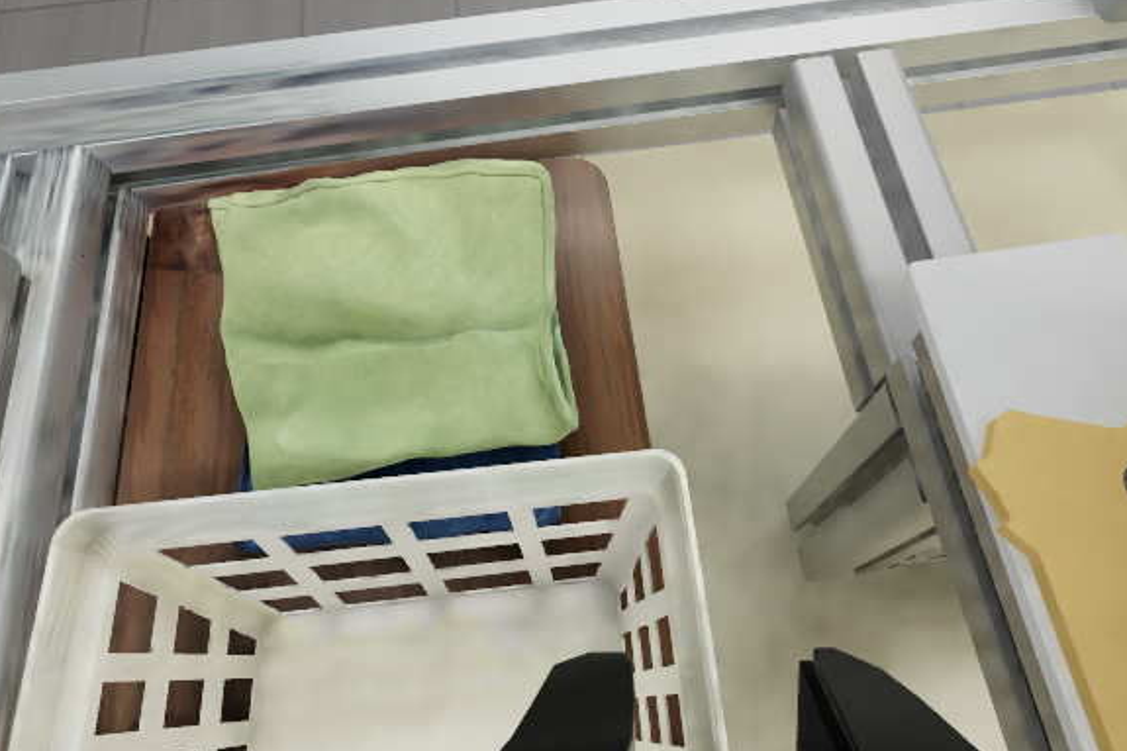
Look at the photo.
Q: gripper aperture needed for the green cloth at (x=326, y=304)?
A: 2.0 cm
B: 6.0 cm
C: 10.3 cm
D: 3.5 cm
A: C: 10.3 cm
